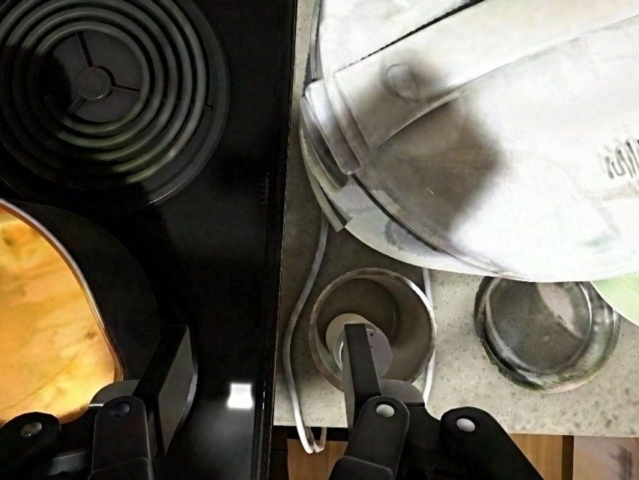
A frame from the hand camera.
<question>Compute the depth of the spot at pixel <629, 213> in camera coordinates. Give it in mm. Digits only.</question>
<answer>249</answer>
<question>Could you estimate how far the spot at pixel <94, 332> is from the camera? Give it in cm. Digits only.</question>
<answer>40.2</answer>
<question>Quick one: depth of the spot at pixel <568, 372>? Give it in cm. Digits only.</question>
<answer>48.5</answer>
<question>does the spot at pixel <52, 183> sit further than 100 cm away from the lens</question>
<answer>No.</answer>
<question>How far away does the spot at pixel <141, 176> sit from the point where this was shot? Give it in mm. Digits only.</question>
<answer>411</answer>
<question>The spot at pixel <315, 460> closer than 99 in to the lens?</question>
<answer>Yes.</answer>
